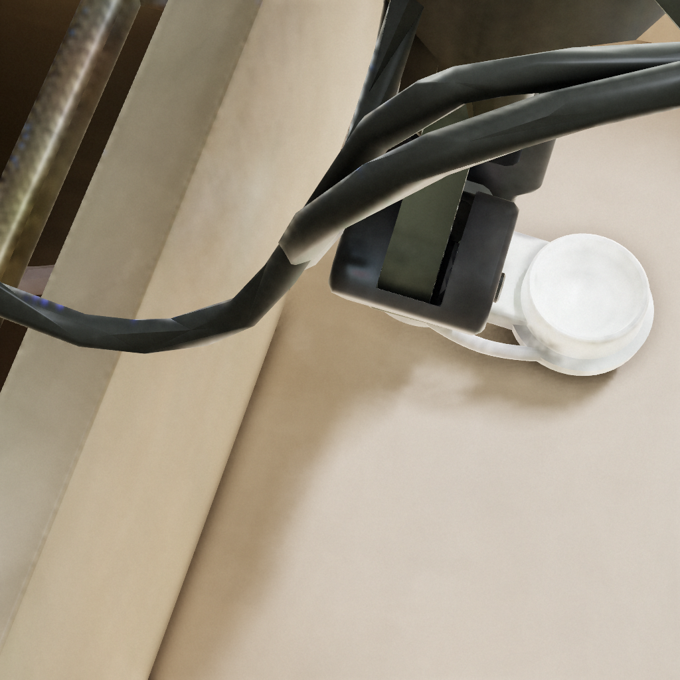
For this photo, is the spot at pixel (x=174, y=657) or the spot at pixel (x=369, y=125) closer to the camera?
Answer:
The spot at pixel (x=369, y=125).
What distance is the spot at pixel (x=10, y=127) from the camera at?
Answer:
Approx. 1367 millimeters.
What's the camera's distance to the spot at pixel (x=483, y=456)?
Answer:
Approx. 470 millimeters.
